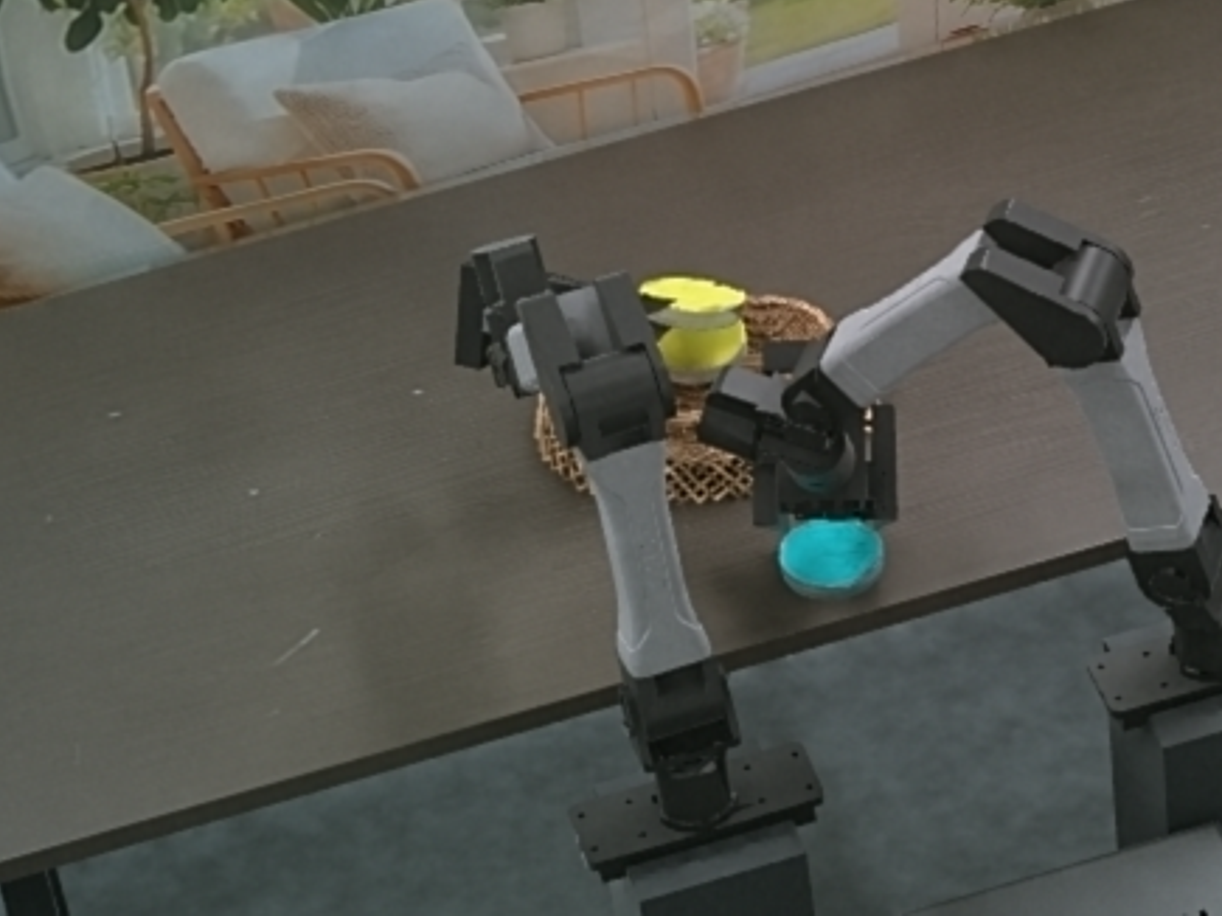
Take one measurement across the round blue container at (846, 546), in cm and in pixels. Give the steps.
Physical size ≈ 8.6 cm
Edges: (780, 560), (881, 560)
Size in pixels = 881 − 780 = 101 px
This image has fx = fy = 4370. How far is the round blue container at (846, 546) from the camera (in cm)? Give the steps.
Depth = focal length × physical size / size in pixels = 4370 × 8.6 / 101 = 372.1 cm
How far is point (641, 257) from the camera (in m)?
4.120
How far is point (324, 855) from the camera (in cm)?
457.0
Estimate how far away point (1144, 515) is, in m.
3.502
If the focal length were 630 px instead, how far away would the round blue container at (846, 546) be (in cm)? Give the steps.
Depth = focal length × physical size / size in pixels = 630 × 8.6 / 101 = 53.6 cm
